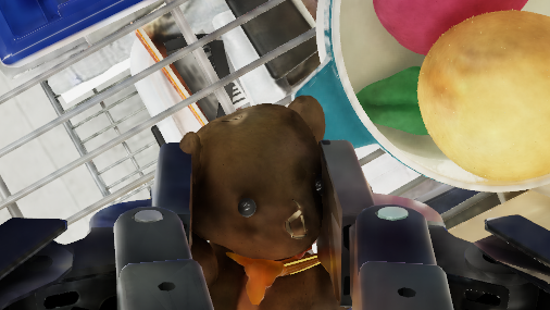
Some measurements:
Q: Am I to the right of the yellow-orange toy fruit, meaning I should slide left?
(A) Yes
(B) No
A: B
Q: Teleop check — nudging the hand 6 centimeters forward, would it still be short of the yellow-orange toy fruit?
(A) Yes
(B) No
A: A
